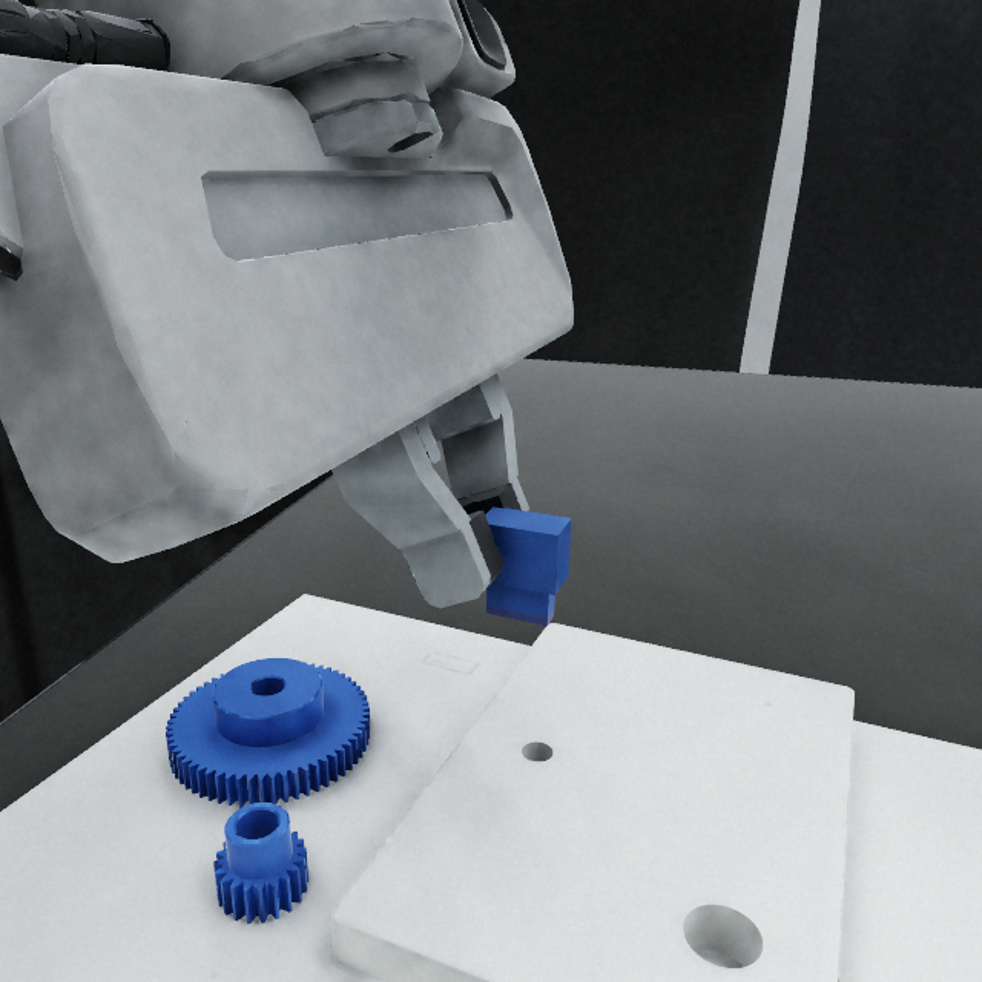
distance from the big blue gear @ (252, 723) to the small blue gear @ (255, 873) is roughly 0.05 metres
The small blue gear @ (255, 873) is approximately 0.02 metres in width.
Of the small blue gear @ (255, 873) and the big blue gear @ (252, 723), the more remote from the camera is the big blue gear.
